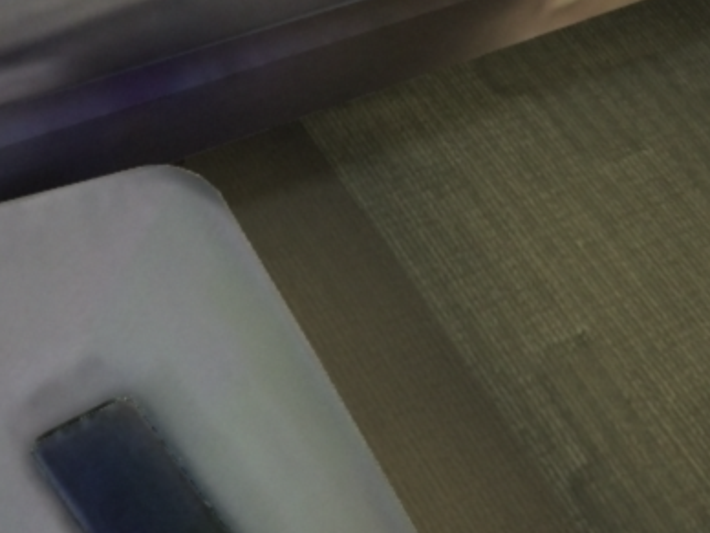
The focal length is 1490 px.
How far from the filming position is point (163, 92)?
4.516ft

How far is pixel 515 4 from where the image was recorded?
1.573 m

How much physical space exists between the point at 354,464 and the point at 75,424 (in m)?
0.187

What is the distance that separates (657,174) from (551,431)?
39.2 centimetres

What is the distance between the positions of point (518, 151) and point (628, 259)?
0.185 metres

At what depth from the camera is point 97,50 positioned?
1293 millimetres

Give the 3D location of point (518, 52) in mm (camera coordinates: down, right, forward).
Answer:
(-267, 204, 1861)

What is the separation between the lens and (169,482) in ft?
3.156

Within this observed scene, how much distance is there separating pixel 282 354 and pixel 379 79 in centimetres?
56.4

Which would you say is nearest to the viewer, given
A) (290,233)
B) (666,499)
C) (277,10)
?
(277,10)

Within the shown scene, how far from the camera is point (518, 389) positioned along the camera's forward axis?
1.575 metres

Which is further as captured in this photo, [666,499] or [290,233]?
[290,233]

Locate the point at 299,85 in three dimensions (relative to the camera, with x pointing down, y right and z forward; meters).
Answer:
(-0.180, -0.055, 1.479)

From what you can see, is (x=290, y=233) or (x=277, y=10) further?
(x=290, y=233)

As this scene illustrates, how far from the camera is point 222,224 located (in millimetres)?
1110

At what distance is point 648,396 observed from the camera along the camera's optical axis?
1.596 meters

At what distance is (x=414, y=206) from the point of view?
66.67 inches

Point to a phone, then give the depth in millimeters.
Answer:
[118, 504], 946 millimeters
